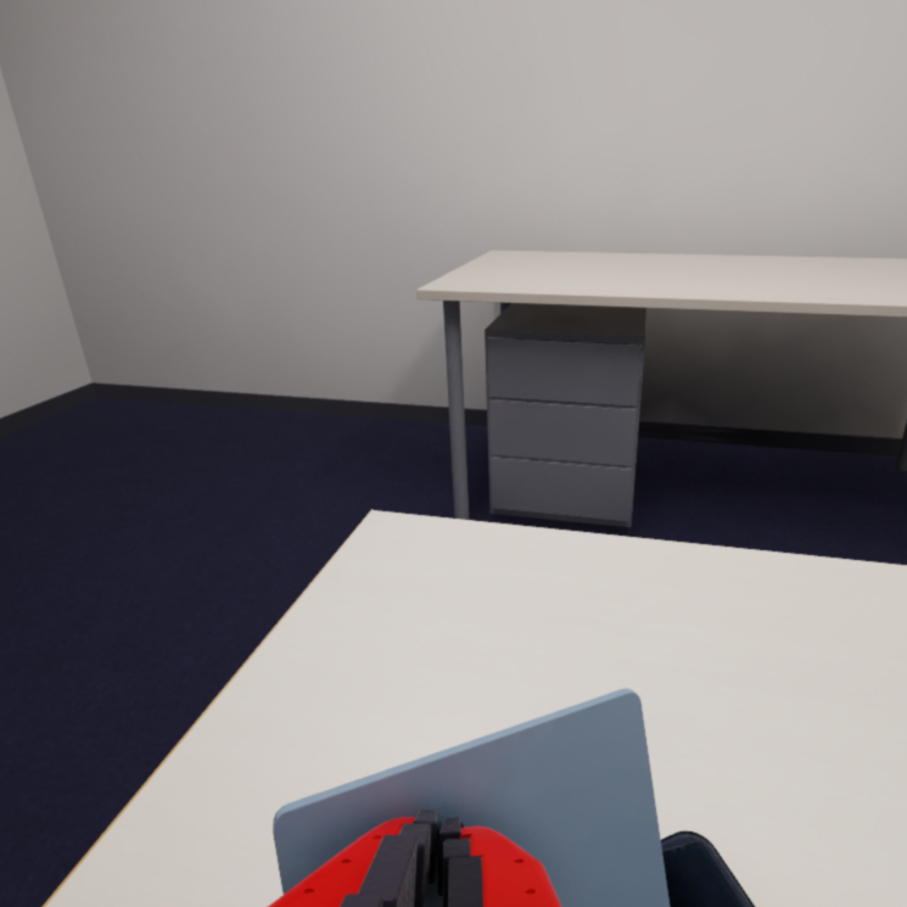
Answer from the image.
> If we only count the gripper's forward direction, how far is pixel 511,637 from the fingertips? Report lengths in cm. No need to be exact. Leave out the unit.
27
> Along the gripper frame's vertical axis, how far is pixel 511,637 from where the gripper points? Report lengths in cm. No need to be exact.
down 2
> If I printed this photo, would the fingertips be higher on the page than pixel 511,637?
no
